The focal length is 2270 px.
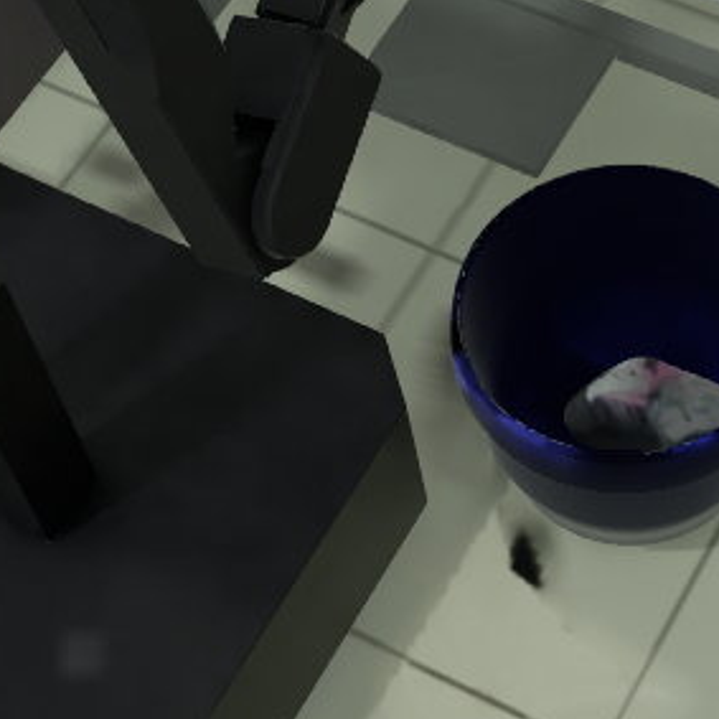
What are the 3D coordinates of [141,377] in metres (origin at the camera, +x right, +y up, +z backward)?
(-0.217, -0.017, -2.285)

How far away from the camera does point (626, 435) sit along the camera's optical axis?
2.359m

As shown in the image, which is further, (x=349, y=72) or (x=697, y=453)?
(x=697, y=453)

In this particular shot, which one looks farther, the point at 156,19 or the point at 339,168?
the point at 339,168

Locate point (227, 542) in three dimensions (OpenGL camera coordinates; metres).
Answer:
(-0.124, -0.172, -2.180)

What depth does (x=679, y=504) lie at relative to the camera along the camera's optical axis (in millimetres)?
2254

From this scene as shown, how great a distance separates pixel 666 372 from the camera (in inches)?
92.05

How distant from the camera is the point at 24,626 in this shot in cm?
216.4

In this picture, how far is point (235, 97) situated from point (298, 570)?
0.616 metres

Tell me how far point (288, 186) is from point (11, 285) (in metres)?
0.772

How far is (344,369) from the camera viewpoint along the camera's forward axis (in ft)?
7.410

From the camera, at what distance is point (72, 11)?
1513mm

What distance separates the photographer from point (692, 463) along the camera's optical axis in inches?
85.18

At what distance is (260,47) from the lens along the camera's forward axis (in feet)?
5.519

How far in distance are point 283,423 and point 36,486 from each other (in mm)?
252

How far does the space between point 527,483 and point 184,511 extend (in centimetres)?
35.0

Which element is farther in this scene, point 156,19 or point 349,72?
point 349,72

